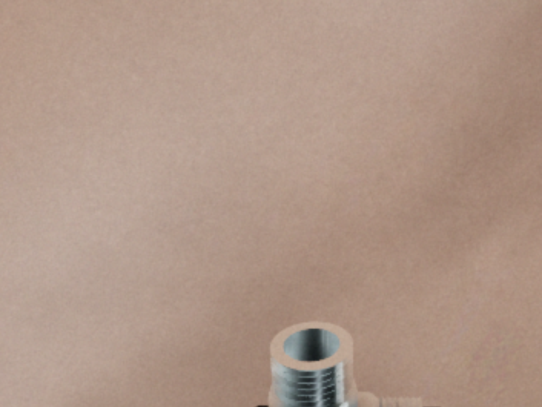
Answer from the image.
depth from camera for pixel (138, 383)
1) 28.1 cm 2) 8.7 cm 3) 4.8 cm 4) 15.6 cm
1
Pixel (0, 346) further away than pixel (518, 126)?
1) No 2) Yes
2
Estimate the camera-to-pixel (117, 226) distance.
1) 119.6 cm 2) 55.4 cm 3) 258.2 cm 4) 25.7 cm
4
